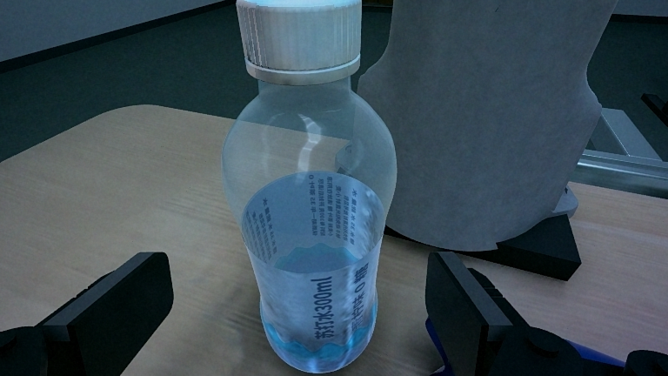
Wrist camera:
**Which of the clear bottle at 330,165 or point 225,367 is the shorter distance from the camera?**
clear bottle at 330,165

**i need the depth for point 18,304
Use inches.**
7.6

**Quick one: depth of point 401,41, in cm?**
17.2

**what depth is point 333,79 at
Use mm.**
77

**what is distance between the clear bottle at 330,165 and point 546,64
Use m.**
0.127

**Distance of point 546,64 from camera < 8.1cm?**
no

